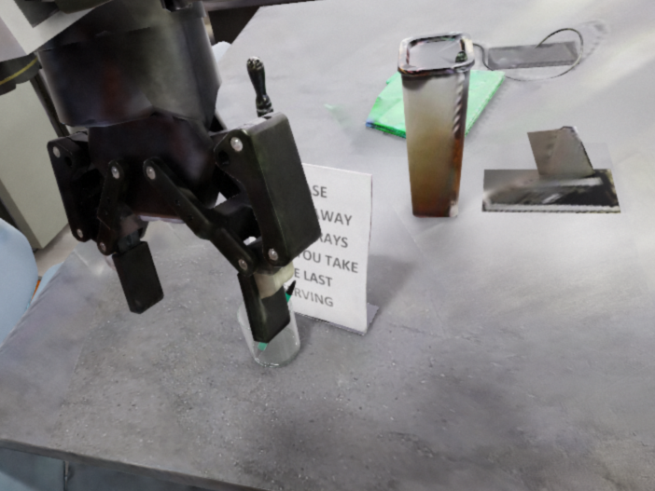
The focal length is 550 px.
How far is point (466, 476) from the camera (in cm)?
65.1
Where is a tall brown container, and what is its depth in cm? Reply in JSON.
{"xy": [437, 112], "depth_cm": 85.4}
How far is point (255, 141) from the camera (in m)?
0.209
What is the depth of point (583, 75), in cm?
128.0
